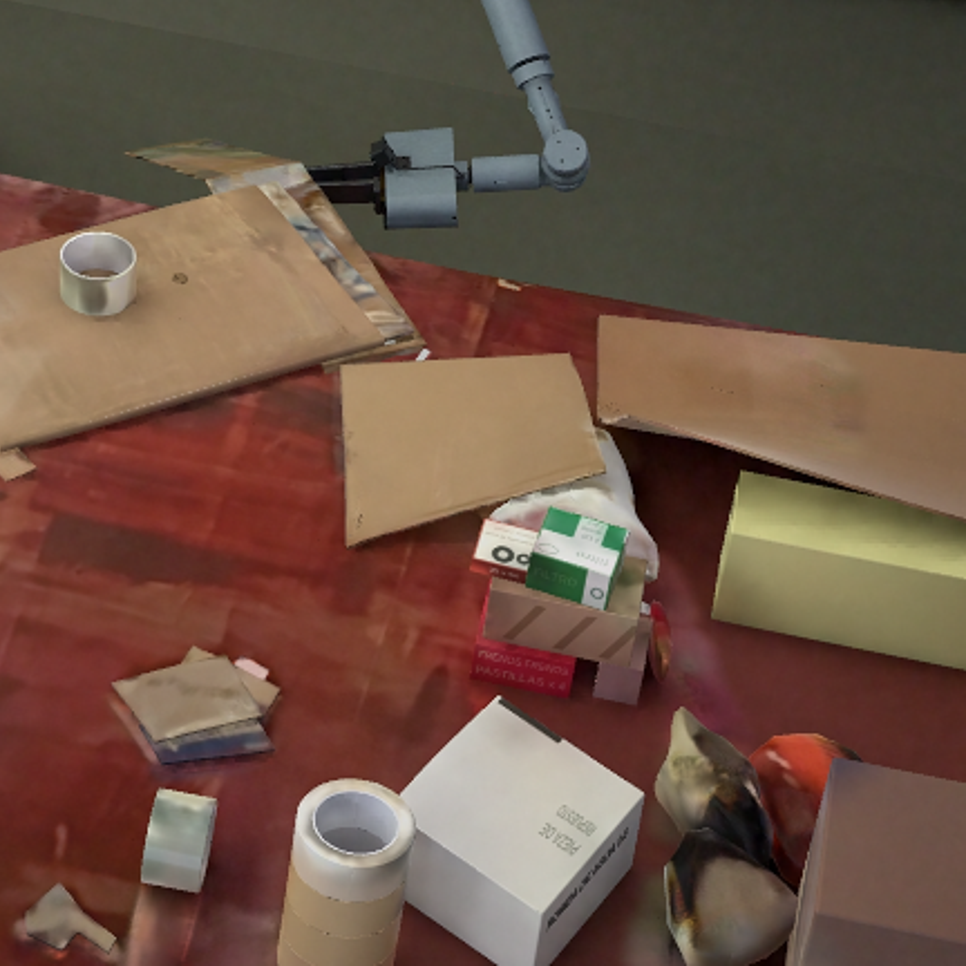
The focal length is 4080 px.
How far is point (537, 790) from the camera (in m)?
3.89
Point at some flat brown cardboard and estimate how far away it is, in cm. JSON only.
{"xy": [282, 276], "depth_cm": 458.8}
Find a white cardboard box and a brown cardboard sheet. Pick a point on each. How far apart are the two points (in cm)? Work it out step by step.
White cardboard box: pixel (504, 819), depth ≈ 385.6 cm
Brown cardboard sheet: pixel (466, 457), depth ≈ 436.0 cm
Gap in the image plane ≈ 31.7 cm
Depth gap = 436.0 − 385.6 = 50.4 cm
Total distance = √(gap in the image plane² + depth gap²) = √(31.7² + 50.4²) = 59.5 cm
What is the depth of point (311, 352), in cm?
450.0
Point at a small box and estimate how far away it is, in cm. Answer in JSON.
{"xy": [620, 680], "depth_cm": 412.0}
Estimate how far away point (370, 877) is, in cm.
368.5
